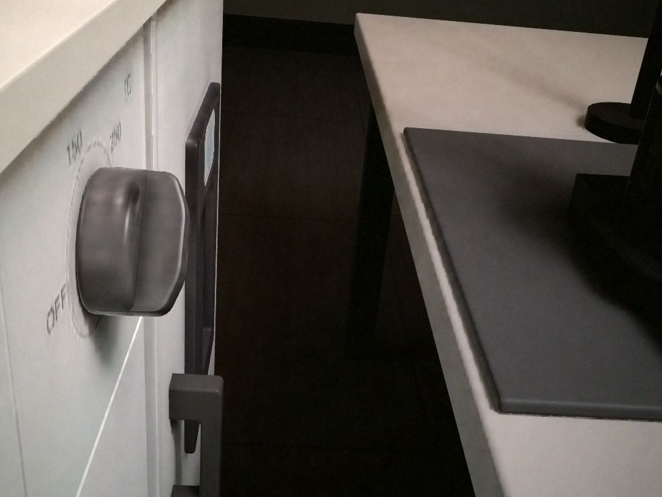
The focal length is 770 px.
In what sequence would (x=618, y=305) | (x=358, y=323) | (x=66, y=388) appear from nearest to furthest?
1. (x=66, y=388)
2. (x=618, y=305)
3. (x=358, y=323)

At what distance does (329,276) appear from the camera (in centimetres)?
121.4

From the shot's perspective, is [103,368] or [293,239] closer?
[103,368]

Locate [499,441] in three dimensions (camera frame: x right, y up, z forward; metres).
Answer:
(0.052, -0.060, 0.240)

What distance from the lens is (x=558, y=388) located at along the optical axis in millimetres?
257

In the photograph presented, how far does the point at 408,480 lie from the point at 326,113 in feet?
4.248

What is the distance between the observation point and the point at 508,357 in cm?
27.1

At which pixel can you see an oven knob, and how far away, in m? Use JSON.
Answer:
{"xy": [127, 226], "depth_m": 0.191}

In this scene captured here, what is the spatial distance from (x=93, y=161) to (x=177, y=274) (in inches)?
1.46

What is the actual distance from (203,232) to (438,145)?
0.152 meters

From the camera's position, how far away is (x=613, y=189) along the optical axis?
14.24 inches

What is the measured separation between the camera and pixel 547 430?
24.7 centimetres

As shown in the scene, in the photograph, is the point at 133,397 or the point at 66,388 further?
the point at 133,397

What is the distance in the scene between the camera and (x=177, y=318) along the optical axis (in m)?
0.389

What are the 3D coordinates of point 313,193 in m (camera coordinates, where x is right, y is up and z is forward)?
(-0.034, 0.107, 1.505)

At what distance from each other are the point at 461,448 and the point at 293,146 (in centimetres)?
99.7

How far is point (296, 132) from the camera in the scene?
1823 mm

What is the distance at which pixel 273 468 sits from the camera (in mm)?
829
